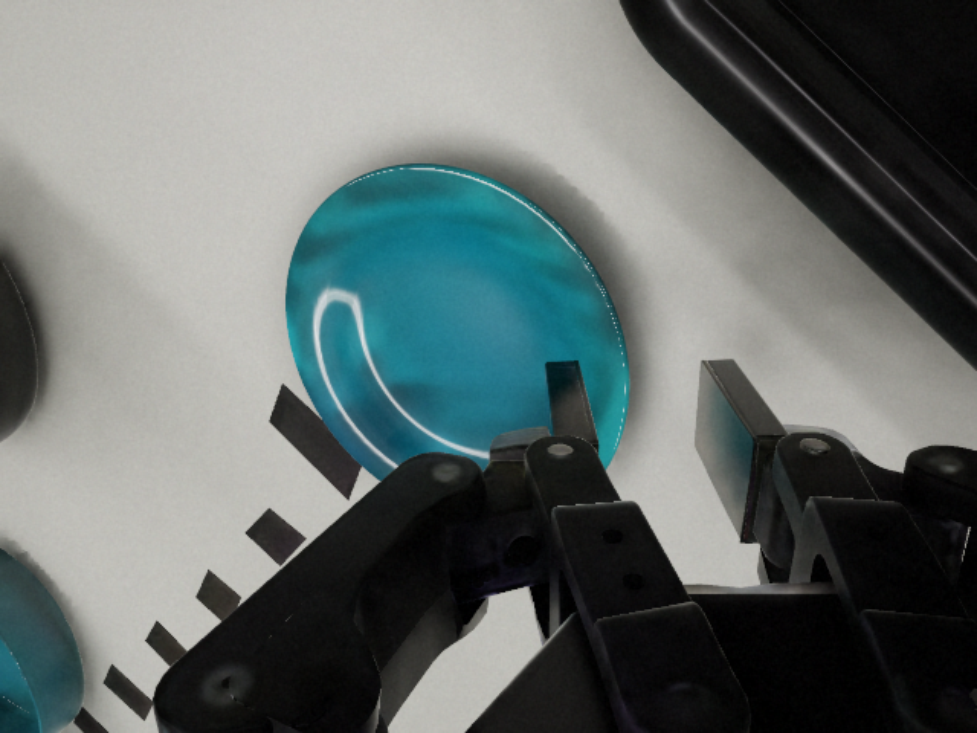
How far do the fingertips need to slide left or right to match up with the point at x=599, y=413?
Roughly 0.4 centimeters left for the point at x=599, y=413.
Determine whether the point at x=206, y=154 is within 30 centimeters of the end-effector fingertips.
yes
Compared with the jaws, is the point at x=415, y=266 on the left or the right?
Hmm, left.
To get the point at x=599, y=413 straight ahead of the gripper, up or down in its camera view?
Go down.
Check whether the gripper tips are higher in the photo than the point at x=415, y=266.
No.
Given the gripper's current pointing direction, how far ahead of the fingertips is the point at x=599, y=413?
2.4 centimeters in the pointing direction.
